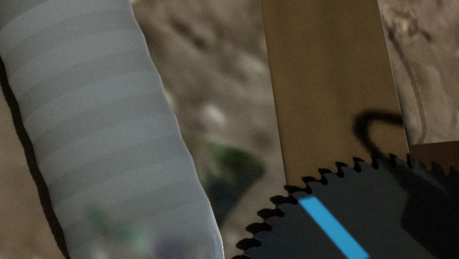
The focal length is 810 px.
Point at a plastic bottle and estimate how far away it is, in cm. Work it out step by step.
Position in the image: (92, 78)
Endpoints: (35, 158), (170, 105)
Span in pixels = √((170 - 35)² + (158 - 105)²) = 145 px
Physical span ≈ 6.1 cm
Depth = focal length · physical span / span in pixels = 810 · 6.1 / 145 = 34.1 cm
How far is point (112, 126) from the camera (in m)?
0.33
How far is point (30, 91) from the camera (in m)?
0.34
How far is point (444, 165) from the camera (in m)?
0.56
